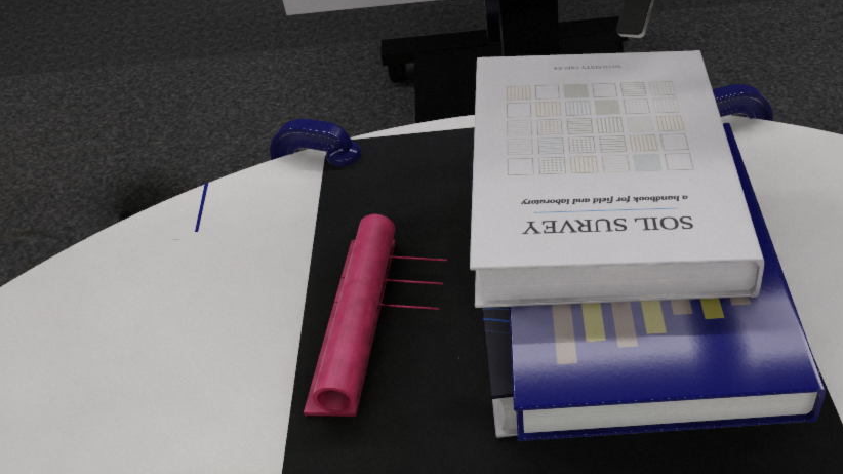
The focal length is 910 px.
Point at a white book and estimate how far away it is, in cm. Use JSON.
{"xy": [621, 214], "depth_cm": 59.0}
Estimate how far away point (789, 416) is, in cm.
54.8
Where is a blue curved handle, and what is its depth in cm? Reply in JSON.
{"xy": [332, 132], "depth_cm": 81.7}
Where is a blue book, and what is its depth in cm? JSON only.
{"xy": [672, 348], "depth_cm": 55.2}
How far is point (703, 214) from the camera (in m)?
0.588
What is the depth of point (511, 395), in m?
0.573
